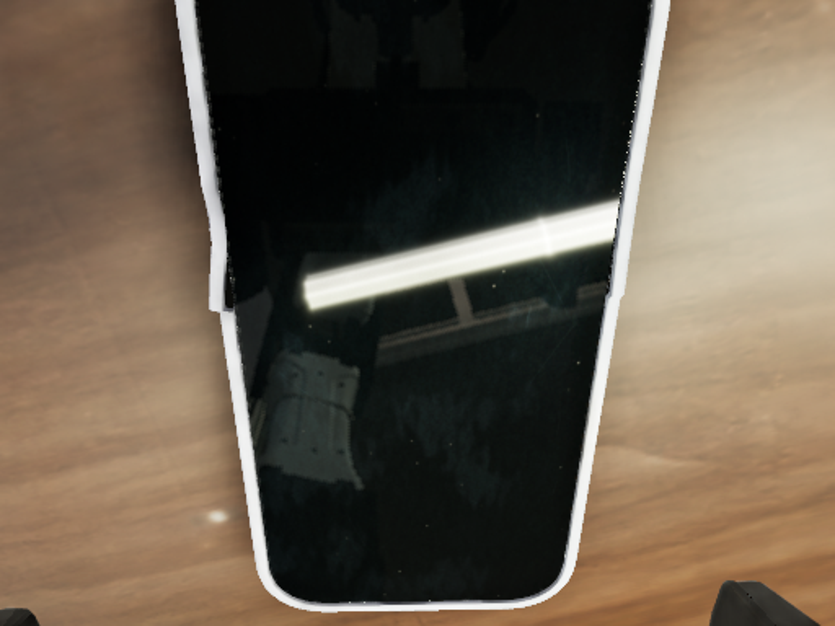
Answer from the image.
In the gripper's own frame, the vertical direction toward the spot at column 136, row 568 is down.
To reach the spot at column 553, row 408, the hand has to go right.
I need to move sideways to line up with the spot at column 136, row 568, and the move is 65 mm left.
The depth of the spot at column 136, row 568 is 179 mm.
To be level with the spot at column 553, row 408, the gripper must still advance 52 mm.
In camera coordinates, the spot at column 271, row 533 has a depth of 158 mm.
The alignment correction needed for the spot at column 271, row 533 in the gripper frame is 26 mm left and 36 mm down.
